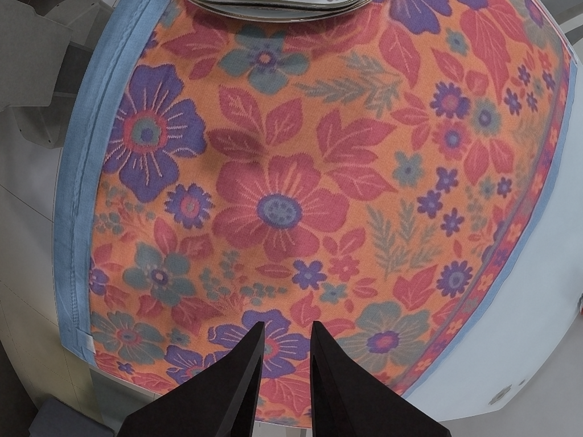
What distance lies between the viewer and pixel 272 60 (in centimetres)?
18.3

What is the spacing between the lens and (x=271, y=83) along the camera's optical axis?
18.9 cm

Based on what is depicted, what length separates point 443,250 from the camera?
25.0 cm

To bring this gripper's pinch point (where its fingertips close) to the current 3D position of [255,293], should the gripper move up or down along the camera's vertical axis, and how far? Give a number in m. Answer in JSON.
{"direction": "down", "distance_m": 0.025}

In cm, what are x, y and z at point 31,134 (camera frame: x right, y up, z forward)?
(-81.8, 26.4, 48.3)

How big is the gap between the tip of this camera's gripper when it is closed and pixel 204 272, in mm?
158

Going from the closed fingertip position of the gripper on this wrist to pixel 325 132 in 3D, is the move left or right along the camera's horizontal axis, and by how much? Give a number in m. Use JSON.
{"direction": "right", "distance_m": 0.030}

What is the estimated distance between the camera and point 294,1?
12.6 centimetres

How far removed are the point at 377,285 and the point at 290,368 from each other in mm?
154

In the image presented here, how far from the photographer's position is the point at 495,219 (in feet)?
0.80

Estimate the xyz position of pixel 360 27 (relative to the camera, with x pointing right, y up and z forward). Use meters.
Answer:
(0.060, 0.166, 0.176)

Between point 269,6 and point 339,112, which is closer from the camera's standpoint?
point 269,6

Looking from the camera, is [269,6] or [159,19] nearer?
[269,6]

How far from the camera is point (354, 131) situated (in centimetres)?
20.7

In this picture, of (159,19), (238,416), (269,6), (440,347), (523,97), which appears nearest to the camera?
(238,416)

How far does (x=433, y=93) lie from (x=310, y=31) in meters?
0.12

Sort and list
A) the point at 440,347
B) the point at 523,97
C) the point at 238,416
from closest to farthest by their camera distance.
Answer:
the point at 238,416, the point at 523,97, the point at 440,347

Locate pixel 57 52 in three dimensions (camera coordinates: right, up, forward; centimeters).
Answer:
(-44.2, 31.4, 27.0)

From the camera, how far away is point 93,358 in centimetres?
27.1

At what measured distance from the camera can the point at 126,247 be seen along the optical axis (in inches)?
8.90

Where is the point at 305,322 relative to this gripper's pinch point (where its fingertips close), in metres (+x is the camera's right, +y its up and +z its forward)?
(0.017, -0.064, 0.159)

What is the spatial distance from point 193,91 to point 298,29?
0.10 meters

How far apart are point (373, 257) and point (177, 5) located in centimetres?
30.3

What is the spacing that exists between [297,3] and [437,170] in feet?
0.63

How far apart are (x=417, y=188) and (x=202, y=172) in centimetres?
19.7

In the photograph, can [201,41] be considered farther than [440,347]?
No

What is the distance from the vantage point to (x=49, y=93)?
0.30 meters
